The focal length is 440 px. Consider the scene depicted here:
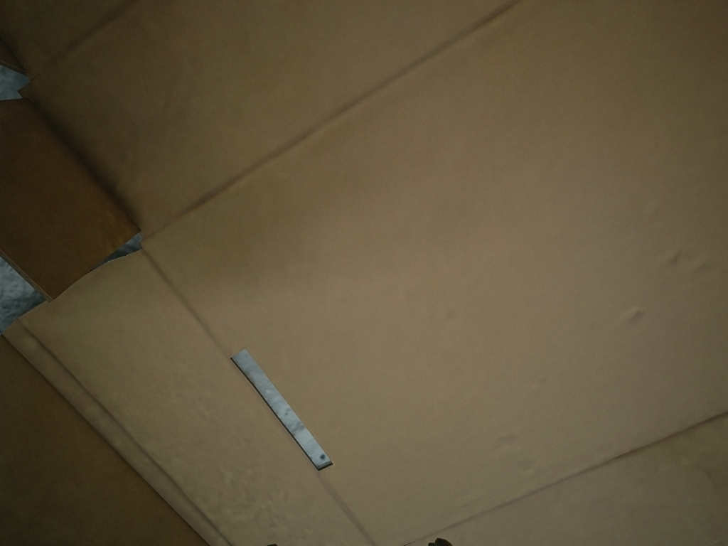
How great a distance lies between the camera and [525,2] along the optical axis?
11.7cm

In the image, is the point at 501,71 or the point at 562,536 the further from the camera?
the point at 562,536

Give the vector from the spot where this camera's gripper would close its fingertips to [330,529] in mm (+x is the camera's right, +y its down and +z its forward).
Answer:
(-12, 45, 92)

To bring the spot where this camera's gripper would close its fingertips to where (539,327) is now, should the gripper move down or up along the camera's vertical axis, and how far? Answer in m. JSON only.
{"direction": "up", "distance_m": 0.041}

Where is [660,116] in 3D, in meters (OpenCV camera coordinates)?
(0.085, -0.045, 0.126)

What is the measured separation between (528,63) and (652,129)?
4.2cm

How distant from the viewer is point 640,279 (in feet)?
0.468

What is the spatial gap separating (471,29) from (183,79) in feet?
0.262

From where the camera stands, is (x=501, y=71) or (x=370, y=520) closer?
(x=501, y=71)

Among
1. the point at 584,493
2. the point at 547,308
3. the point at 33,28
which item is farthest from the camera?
the point at 584,493

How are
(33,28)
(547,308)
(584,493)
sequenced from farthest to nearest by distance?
(584,493), (547,308), (33,28)

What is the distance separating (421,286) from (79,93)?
11.4 cm

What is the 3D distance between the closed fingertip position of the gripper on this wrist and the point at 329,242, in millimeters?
87

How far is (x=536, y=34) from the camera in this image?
120 mm

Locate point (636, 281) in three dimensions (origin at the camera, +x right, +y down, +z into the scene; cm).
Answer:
(8.8, 0.3, 14.3)

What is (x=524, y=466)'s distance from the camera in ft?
0.553

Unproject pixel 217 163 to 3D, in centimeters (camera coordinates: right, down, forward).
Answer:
(-4.4, -3.3, 13.2)

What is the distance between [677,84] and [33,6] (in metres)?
0.175

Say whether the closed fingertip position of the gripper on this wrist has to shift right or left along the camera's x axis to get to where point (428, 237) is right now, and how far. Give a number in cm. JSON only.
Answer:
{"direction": "right", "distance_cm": 2.2}

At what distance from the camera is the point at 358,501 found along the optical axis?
0.176 meters

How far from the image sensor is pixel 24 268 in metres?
0.097

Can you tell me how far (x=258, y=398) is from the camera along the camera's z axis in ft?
0.530

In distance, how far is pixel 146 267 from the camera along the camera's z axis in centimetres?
14.4

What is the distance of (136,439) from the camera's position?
0.164 m

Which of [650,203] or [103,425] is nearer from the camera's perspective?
[650,203]

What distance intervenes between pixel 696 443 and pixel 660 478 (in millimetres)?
18

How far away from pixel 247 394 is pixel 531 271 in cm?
10.8
